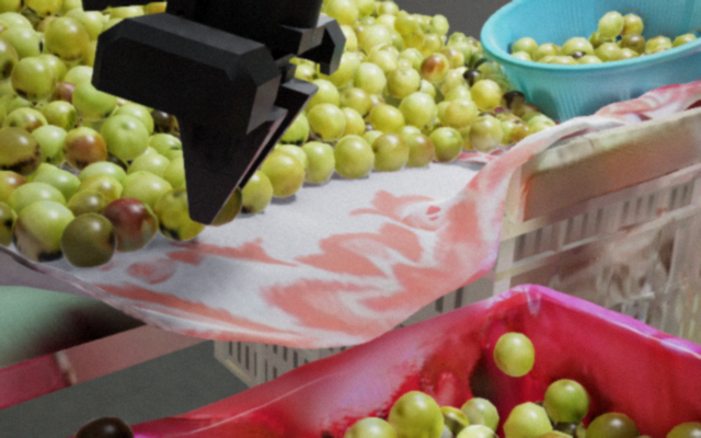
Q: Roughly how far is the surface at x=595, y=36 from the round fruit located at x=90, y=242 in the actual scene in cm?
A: 65.4 centimetres
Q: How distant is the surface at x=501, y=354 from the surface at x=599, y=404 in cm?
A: 7.5 centimetres
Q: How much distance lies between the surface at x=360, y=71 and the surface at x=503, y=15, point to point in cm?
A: 26.1 centimetres
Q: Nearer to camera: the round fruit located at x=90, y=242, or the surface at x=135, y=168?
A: the round fruit located at x=90, y=242
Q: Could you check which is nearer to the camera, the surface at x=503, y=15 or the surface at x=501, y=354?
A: the surface at x=501, y=354
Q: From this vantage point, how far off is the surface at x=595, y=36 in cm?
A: 84.3 centimetres
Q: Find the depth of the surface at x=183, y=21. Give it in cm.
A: 29.2 centimetres
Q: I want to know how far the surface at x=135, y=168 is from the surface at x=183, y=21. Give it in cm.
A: 24.4 centimetres
